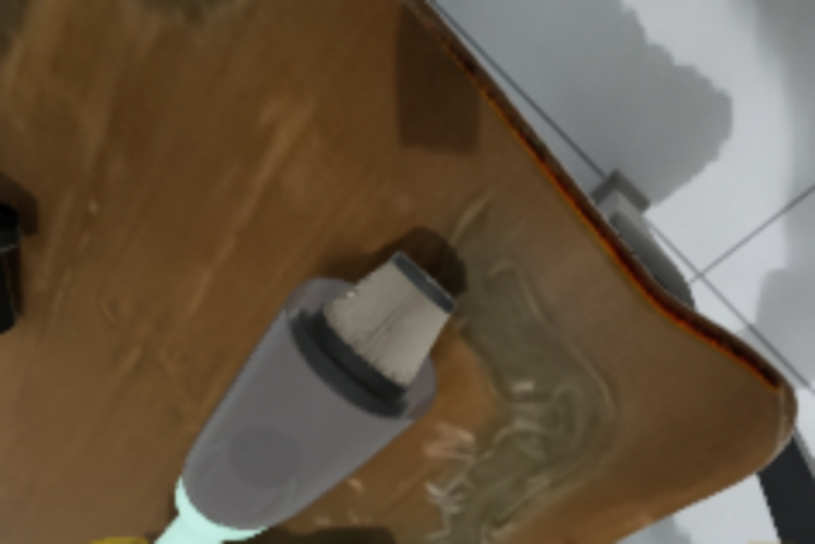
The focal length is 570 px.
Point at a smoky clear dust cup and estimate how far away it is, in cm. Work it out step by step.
Location: (228, 487)
Opposite edges: (237, 373), (348, 474)
Size in pixels = √((348 - 237)² + (474 - 373)²) = 150 px
Real size ≈ 6.8 cm
Distance = focal length × real size / size in pixels = 570 × 6.8 / 150 = 25.8 cm
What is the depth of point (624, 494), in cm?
29.3
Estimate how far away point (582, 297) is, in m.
0.260
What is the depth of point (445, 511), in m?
0.336
